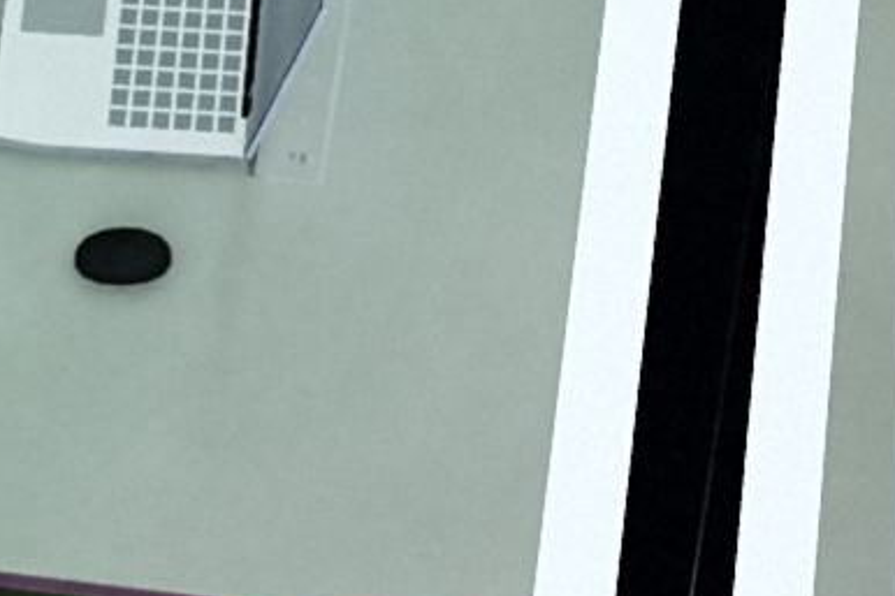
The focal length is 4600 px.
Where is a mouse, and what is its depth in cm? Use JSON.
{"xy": [126, 256], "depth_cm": 424.8}
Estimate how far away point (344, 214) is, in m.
4.32
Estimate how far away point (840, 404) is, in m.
4.19
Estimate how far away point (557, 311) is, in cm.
425.3
